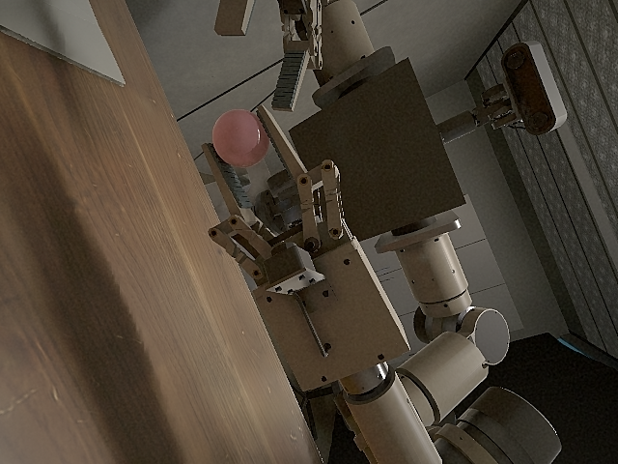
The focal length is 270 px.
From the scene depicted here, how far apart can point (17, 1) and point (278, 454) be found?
1.835ft

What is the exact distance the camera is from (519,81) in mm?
456

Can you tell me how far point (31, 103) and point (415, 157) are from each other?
0.52 m

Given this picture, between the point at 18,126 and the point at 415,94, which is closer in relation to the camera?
the point at 18,126

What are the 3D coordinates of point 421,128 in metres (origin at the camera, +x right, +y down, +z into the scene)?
(0.206, -0.190, 0.492)

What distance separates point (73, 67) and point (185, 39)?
0.86 meters

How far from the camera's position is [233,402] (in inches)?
12.22

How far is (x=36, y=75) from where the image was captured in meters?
0.24

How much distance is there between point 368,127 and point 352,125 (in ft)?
0.10

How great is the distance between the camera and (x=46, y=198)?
21.0cm

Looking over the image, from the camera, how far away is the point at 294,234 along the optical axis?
192 mm

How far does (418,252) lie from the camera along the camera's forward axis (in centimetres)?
56.3

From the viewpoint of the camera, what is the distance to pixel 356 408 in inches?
7.28

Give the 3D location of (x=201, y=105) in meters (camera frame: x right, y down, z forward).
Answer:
(-0.522, -0.611, 1.302)

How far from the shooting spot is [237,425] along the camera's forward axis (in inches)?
11.90

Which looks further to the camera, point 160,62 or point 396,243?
point 160,62

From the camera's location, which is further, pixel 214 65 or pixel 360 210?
pixel 214 65

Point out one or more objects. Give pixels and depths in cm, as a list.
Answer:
- small pink ball (231, 138): 18.2 cm
